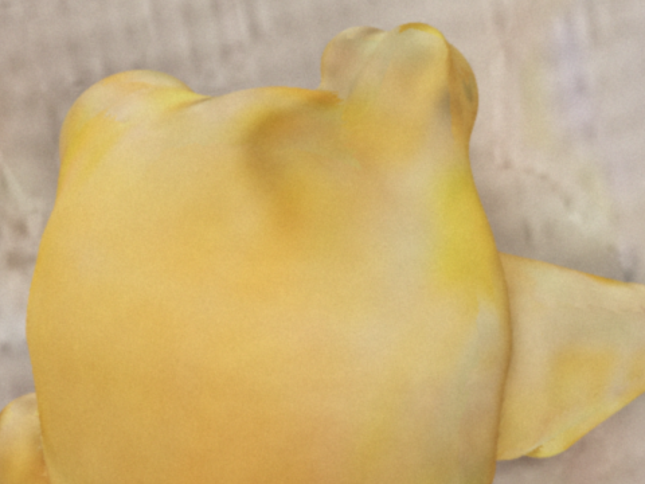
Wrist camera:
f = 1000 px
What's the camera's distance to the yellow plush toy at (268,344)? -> The depth is 0.180 m.
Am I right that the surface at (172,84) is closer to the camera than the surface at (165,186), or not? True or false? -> False.
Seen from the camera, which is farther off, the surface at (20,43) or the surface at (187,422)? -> The surface at (20,43) is farther.
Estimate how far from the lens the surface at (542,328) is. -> The depth is 0.229 m.
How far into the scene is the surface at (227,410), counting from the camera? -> Its depth is about 0.182 m.
